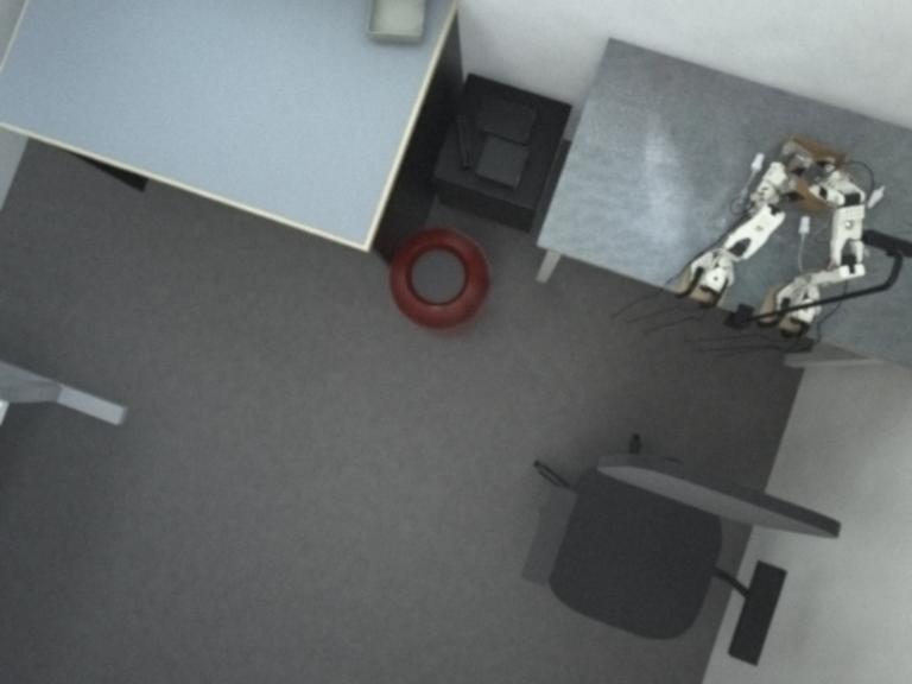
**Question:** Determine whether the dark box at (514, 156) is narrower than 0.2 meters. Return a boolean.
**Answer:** false

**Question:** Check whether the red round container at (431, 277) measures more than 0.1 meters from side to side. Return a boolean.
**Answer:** true

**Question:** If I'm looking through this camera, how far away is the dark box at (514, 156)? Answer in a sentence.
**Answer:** The distance from the camera to the dark box at (514, 156) is 2.06 meters.

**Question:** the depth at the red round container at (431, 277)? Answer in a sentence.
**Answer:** The red round container at (431, 277) is at a depth of 1.93 meters.

